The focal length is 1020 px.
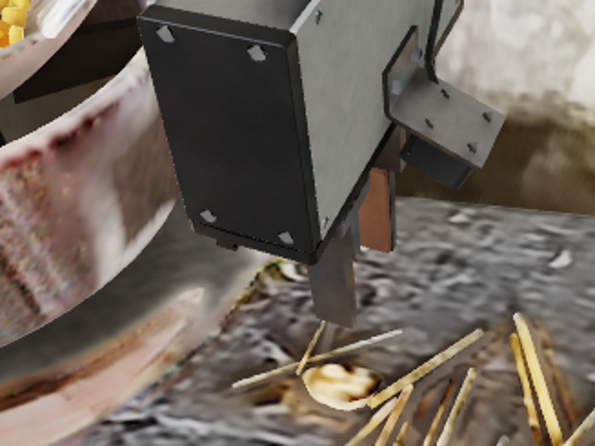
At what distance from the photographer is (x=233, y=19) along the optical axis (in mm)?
256

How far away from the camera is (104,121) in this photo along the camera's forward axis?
37.7cm

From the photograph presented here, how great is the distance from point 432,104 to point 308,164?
0.075 meters

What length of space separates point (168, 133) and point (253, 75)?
0.043m

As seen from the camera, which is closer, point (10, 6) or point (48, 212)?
point (48, 212)

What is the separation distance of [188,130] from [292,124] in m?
0.036

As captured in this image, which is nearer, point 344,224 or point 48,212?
point 344,224

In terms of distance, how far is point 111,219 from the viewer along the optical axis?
0.399 metres

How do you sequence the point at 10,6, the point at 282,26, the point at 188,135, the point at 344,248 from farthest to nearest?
1. the point at 10,6
2. the point at 344,248
3. the point at 188,135
4. the point at 282,26

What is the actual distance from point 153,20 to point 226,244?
0.280 ft

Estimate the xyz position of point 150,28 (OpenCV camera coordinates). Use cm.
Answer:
(-3.8, -5.1, 26.3)

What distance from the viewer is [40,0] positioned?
1.583ft

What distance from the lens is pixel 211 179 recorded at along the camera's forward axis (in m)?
0.297

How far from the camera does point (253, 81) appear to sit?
0.853 ft

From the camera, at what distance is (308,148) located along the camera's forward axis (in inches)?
10.90

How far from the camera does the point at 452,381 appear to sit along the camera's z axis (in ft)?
1.500

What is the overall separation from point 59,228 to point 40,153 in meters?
0.033

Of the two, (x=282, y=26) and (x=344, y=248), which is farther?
(x=344, y=248)

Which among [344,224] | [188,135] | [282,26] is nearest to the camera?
[282,26]

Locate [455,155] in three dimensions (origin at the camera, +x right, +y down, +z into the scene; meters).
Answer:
(0.051, -0.022, 0.329)

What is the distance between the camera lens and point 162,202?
0.434m

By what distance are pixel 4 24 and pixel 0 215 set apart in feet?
0.458

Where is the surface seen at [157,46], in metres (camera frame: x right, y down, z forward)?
(-0.037, -0.046, 0.267)
